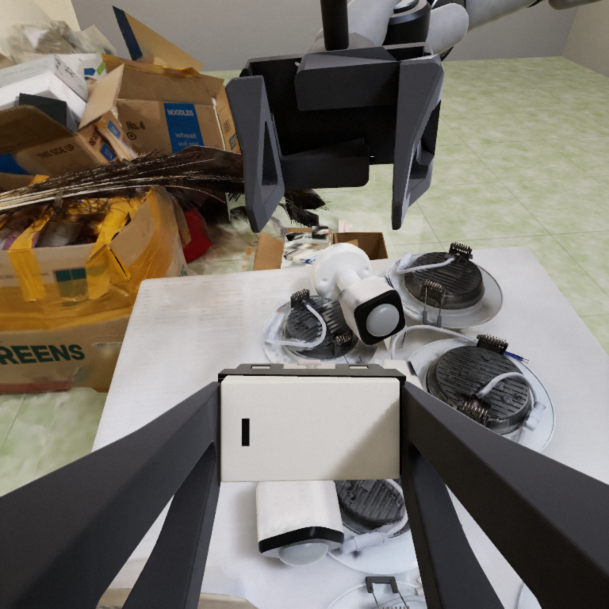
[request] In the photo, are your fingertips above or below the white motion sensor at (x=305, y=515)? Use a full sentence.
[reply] The fingertips appear above the white motion sensor at (x=305, y=515) in the photo.
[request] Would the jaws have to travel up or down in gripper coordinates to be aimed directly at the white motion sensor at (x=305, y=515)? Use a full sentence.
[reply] In the gripper frame, the vertical direction toward the white motion sensor at (x=305, y=515) is down.
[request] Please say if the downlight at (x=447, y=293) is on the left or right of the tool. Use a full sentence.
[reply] For alignment with the downlight at (x=447, y=293), the direction of travel is right.
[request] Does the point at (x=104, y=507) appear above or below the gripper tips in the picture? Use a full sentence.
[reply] The point at (x=104, y=507) appears below the gripper tips in the picture.
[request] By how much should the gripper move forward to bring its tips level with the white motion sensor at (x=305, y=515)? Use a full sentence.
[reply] Moving straight along its axis, the tool tip reaches the level of the white motion sensor at (x=305, y=515) after 8.8 cm.
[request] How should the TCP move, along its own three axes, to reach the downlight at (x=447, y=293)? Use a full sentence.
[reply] The TCP reaches the downlight at (x=447, y=293) after a tool-frame translation of 13.5 cm right, 9.1 cm down and 27.7 cm forward.
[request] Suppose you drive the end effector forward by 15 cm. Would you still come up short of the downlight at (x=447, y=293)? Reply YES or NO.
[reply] YES
